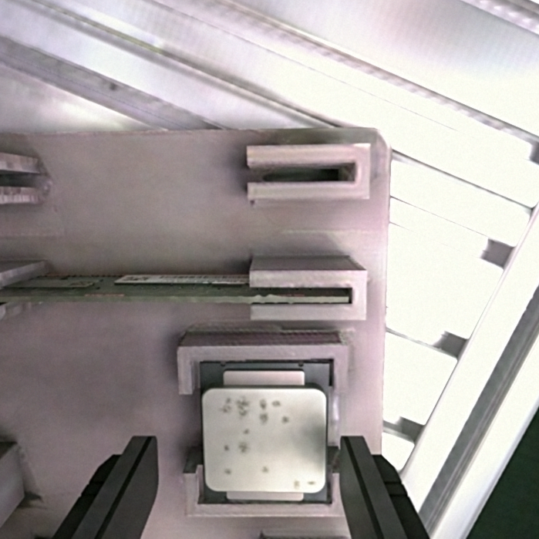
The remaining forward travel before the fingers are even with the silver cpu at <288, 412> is 0.7 cm.
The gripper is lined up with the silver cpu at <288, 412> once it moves 1.3 cm to the right and 1.4 cm up.
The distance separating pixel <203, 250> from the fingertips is 7.3 cm.
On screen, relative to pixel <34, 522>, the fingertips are higher.
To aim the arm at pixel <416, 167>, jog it 6.2 cm to the right and 9.7 cm up.
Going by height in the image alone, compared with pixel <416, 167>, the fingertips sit lower.
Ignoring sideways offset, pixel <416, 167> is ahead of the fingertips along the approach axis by 2.8 cm.
